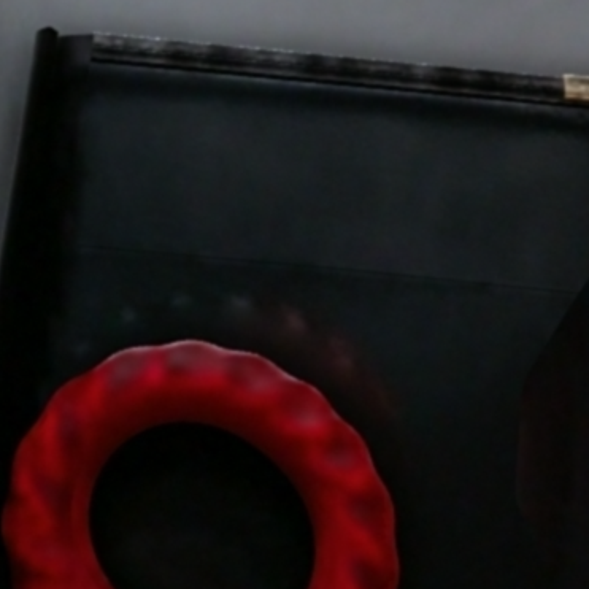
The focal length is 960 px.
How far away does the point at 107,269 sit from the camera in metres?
0.22

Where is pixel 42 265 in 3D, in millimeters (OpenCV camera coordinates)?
(-58, -7, 219)

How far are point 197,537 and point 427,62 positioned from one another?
128 mm

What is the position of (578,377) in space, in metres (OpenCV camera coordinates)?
(0.020, 0.006, 0.069)

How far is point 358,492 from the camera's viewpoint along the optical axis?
0.628ft

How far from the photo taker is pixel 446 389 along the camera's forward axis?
215 millimetres

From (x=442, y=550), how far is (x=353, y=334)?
5.0 cm

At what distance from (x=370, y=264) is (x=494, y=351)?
0.03 metres

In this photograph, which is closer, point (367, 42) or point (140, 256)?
point (140, 256)

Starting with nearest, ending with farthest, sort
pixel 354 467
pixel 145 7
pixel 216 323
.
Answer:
pixel 354 467 → pixel 216 323 → pixel 145 7

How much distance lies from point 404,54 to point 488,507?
0.368ft

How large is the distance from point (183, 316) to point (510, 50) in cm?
10.8

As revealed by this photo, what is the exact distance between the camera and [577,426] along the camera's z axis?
6.9cm

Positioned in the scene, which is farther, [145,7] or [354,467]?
[145,7]

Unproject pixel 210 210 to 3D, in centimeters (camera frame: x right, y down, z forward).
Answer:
(-2.0, -2.0, 22.4)

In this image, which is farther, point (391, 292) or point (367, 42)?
point (367, 42)

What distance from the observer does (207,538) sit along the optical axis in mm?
204

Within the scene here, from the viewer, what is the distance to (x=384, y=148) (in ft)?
0.76

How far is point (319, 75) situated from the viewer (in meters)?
0.23

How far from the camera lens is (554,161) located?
0.760ft

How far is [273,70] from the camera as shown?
233 millimetres

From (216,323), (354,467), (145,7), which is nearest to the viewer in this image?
(354,467)

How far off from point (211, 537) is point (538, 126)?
12.4 cm
